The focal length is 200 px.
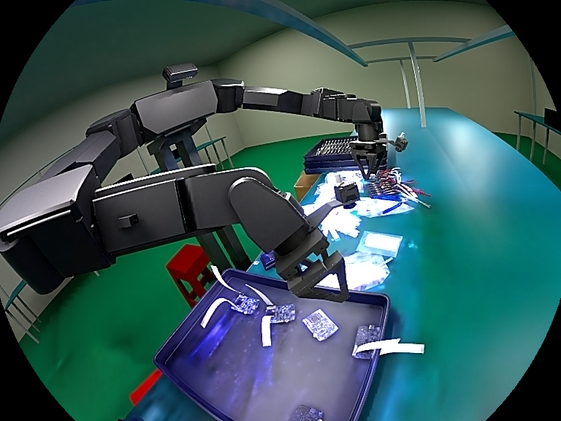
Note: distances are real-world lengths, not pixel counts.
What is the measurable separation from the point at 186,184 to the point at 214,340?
0.33 metres

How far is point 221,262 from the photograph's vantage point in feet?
2.61

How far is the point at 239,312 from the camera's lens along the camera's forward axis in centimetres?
39.8

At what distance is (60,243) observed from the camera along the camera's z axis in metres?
0.11

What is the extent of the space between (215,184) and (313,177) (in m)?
1.27

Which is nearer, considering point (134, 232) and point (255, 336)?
point (134, 232)

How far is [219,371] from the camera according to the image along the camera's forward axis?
28.1 centimetres

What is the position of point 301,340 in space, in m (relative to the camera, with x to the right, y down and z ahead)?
(0.037, 0.232, 0.310)

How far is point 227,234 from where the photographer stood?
2.659ft

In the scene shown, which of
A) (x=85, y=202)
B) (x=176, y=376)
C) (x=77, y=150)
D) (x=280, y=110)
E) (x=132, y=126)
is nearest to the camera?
(x=85, y=202)

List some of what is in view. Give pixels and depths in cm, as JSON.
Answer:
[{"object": "circuit board", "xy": [283, 316], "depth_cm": 36.0}, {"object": "white packet", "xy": [389, 242], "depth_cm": 44.1}]

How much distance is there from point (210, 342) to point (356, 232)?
17.53 inches

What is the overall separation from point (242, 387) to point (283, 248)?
0.27 meters

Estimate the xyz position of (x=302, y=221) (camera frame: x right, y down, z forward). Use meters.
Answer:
(0.023, 0.012, 0.211)

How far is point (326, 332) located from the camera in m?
0.30

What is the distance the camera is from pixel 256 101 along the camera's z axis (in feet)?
2.03

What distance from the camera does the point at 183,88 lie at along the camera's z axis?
460 mm

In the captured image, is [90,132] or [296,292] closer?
[296,292]
